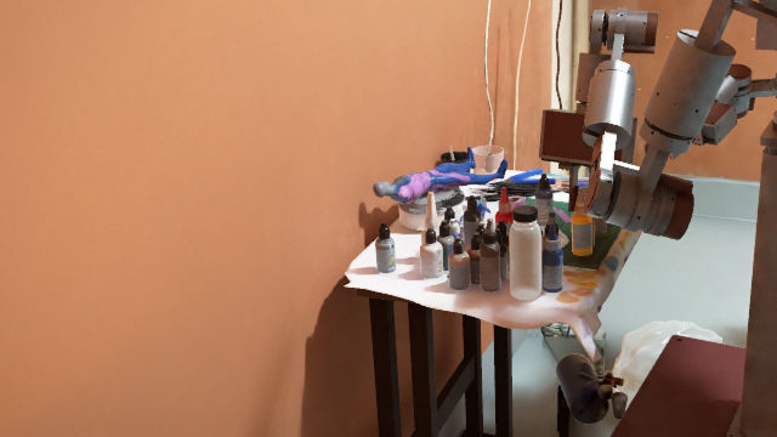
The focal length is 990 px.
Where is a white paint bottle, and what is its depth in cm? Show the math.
Position in the image: (427, 265)
Opposite edges: (431, 244), (431, 278)
Size in the image = 278 − 244 = 34 px
Actual size ≈ 6.1 cm
Depth = focal length × actual size ÷ size in the image = 990 × 6.1 ÷ 34 = 177.6 cm
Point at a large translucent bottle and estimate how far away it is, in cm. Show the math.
Position in the image: (520, 274)
Opposite edges: (509, 260), (541, 260)
Size in the image = 541 − 509 = 32 px
Actual size ≈ 4.9 cm
Depth = focal length × actual size ÷ size in the image = 990 × 4.9 ÷ 32 = 151.6 cm
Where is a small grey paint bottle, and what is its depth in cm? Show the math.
Position in the image: (385, 260)
Opposite edges: (385, 239), (385, 273)
Size in the image = 273 − 239 = 34 px
Actual size ≈ 6.1 cm
Depth = focal length × actual size ÷ size in the image = 990 × 6.1 ÷ 34 = 177.6 cm
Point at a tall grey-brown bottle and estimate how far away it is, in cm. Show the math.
Position in the image: (492, 262)
Opposite edges: (489, 218), (489, 292)
Size in the image = 292 − 218 = 74 px
Actual size ≈ 12.6 cm
Depth = focal length × actual size ÷ size in the image = 990 × 12.6 ÷ 74 = 168.6 cm
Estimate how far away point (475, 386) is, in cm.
235.0
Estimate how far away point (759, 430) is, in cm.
184.3
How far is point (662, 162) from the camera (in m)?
1.40
